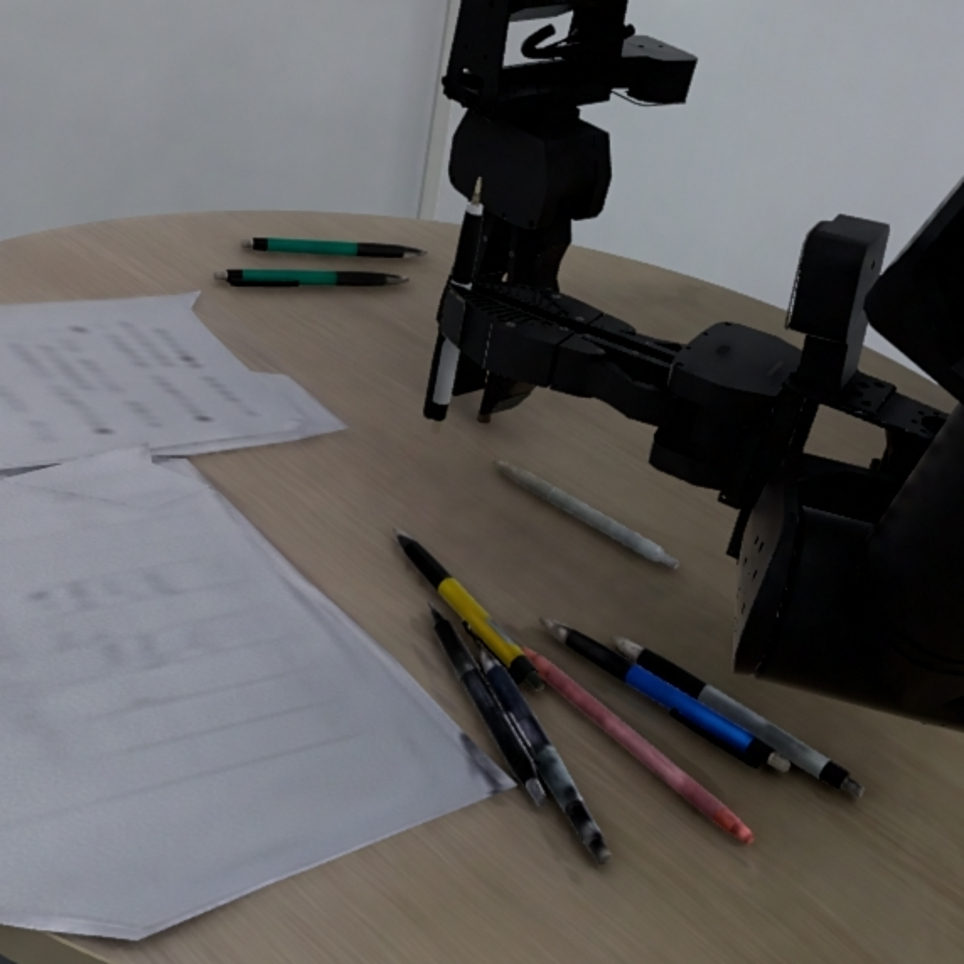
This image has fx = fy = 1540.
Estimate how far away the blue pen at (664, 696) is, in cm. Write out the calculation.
True span ≈ 14.8 cm
Edges: (539, 619), (786, 771)
Span in pixels = √((786 − 539)² + (771 − 619)²) = 290 px
Distance from the camera = focal length × true span / span in pixels = 1540 × 14.8 / 290 = 78.6 cm
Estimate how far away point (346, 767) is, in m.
0.677
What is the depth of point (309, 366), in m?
1.014
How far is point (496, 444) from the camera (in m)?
0.965
